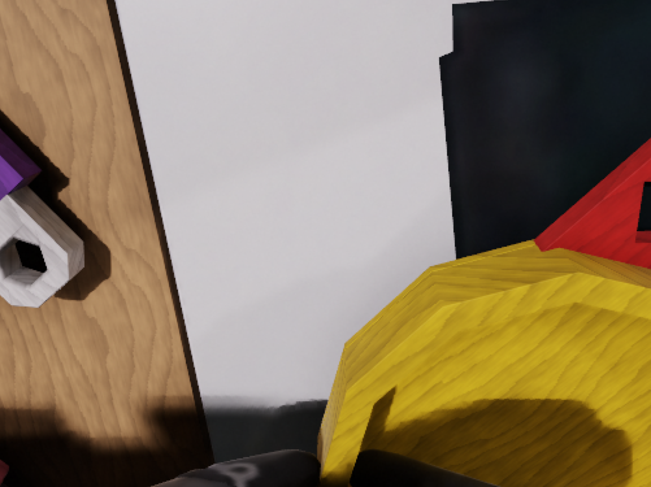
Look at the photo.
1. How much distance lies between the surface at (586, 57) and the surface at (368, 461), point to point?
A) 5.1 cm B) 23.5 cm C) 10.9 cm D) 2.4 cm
C
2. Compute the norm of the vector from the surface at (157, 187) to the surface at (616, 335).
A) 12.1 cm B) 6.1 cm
A
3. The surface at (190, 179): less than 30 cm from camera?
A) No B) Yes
B
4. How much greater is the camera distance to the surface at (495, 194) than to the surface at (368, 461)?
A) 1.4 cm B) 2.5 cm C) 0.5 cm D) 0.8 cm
B
